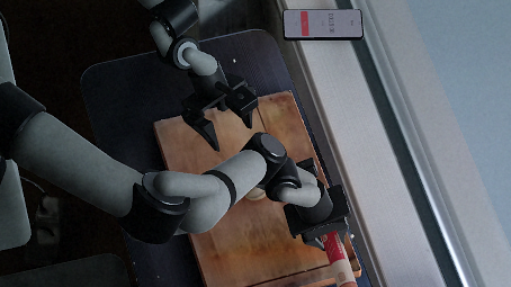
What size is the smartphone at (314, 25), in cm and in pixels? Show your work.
Physical span ≈ 15.6 cm
Opposite edges: (282, 25), (363, 25)
Span in pixels = 363 - 282 = 81 px
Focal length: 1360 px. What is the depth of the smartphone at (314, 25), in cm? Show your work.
Depth = focal length × physical span / span in pixels = 1360 × 15.6 / 81 = 261.9 cm
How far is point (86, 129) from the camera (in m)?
3.312
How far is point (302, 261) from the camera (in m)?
2.332
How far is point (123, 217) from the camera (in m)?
1.818
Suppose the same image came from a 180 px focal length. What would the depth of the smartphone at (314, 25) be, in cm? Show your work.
Depth = focal length × physical span / span in pixels = 180 × 15.6 / 81 = 34.7 cm
